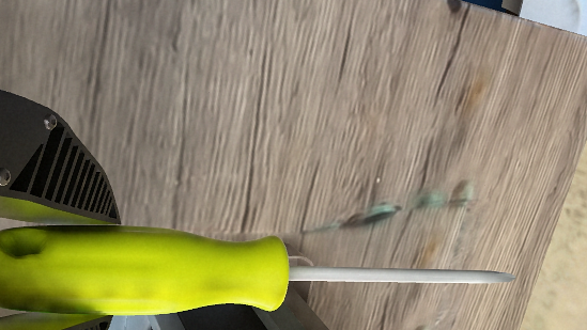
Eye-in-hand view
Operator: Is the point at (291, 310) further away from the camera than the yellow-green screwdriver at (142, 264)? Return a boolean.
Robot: True
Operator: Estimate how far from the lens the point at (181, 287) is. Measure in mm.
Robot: 171
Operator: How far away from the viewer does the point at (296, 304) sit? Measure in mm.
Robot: 335
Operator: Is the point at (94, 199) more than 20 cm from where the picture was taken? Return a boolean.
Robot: False
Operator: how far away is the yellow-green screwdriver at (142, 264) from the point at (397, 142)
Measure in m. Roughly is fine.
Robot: 0.25
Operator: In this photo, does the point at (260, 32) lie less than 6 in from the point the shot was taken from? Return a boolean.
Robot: False
